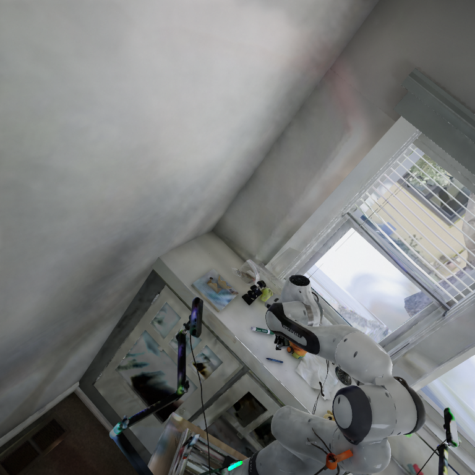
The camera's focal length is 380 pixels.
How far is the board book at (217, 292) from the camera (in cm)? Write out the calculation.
Actual span ~ 16.1 cm
Opposite edges: (201, 276), (228, 303)
Span in pixels = sqrt((228 - 201)**2 + (303 - 276)**2) = 38 px
Depth = focal length * actual span / span in pixels = 380 * 16.1 / 38 = 161.0 cm
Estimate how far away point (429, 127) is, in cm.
140.1
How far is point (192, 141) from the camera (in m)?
1.037
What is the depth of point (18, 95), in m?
0.518
